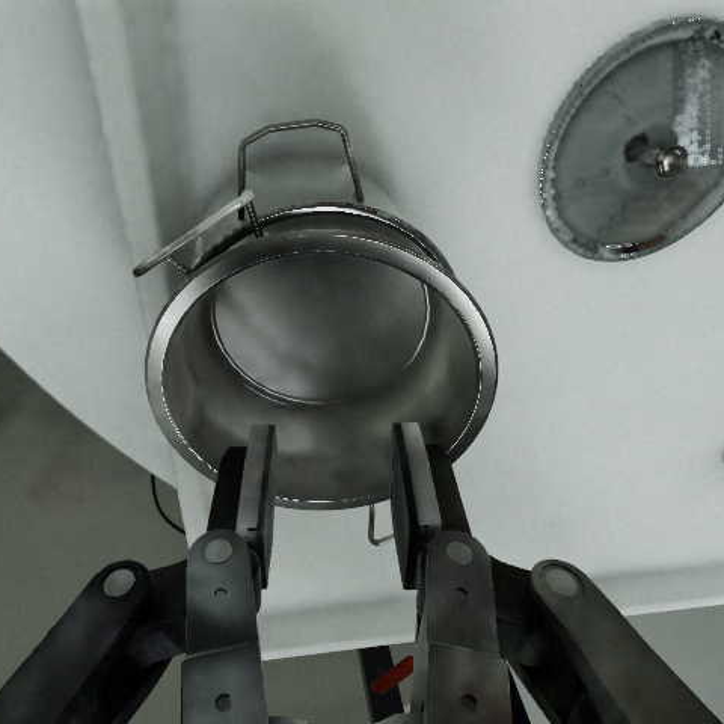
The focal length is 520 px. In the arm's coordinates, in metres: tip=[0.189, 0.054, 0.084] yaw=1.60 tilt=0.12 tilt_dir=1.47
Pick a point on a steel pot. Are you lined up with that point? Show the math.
Steel pot: pixel (349, 186)
Spot straight below the gripper: (310, 338)
Offset right in the picture ≈ 0.015 m
Offset up in the picture ≈ 0.052 m
Picture right, in the arm's axes = (cos(yaw), sin(yaw)) = (cos(1.60), sin(1.60)) = (-0.029, 1.000)
Picture up, in the arm's axes = (-sin(yaw), cos(yaw)) = (-1.000, -0.029)
Move = offset right · picture right + offset up · picture up = 0.015 · (-0.029, 1.000) + 0.052 · (-1.000, -0.029) = (-0.052, 0.013) m
Target = tip + move = (0.189, 0.054) + (-0.052, 0.013) = (0.137, 0.067) m
Distance to move = √((-0.052)² + 0.013²) = 0.054 m
Lined up (within 0.02 m)? 0.054 ≥ 0.02, so no
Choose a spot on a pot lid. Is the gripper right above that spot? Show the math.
Pot lid: pixel (652, 178)
Spot straight below the gripper: (310, 338)
Offset right in the picture ≈ 0.151 m
Offset up in the picture ≈ 0.039 m
Picture right, in the arm's axes = (cos(yaw), sin(yaw)) = (cos(1.60), sin(1.60)) = (-0.029, 1.000)
Picture up, in the arm's axes = (-sin(yaw), cos(yaw)) = (-1.000, -0.029)
Move = offset right · picture right + offset up · picture up = 0.151 · (-0.029, 1.000) + 0.039 · (-1.000, -0.029) = (-0.043, 0.150) m
Target = tip + move = (0.189, 0.054) + (-0.043, 0.150) = (0.146, 0.204) m
Distance to move = √((-0.043)² + 0.150²) = 0.156 m
Lined up (within 0.02 m)? 0.156 ≥ 0.02, so no
